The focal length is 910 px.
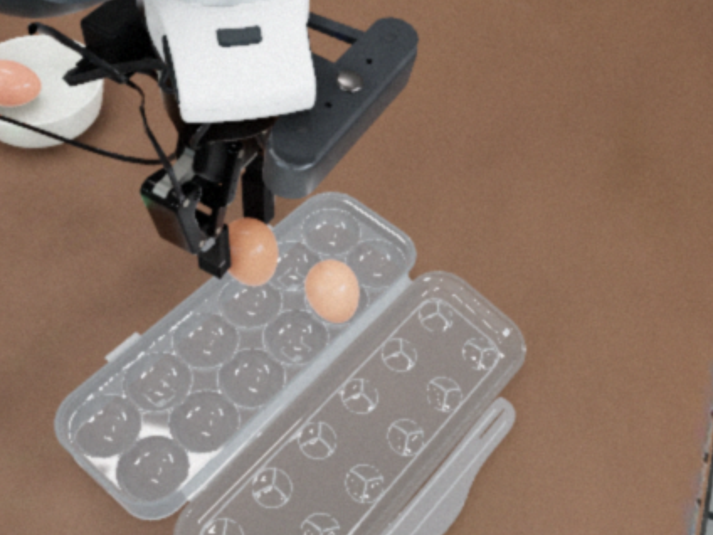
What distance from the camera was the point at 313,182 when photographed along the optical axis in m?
0.45

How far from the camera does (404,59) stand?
481 mm

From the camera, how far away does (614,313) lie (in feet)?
2.43

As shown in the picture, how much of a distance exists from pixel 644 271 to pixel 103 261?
0.45 metres

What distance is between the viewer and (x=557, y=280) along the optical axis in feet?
2.48

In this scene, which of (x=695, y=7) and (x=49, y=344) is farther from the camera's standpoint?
(x=695, y=7)

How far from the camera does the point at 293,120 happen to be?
444mm

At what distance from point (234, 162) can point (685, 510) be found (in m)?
0.40

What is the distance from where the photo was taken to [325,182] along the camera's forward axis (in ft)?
2.65

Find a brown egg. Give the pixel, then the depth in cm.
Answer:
(248, 253), 62.0 cm

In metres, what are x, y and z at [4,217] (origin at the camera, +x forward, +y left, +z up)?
(0.762, 0.293, 0.041)

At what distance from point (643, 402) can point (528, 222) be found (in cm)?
18.8

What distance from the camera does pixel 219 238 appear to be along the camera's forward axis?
585 millimetres

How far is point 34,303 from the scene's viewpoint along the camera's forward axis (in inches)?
28.08

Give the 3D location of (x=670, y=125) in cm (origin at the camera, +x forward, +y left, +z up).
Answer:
(87.8, -30.6, 13.8)

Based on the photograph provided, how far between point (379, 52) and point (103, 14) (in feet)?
0.48

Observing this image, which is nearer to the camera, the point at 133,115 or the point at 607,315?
the point at 607,315

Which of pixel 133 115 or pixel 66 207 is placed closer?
pixel 66 207

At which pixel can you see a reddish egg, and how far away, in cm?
(10, 81), 80.4 cm
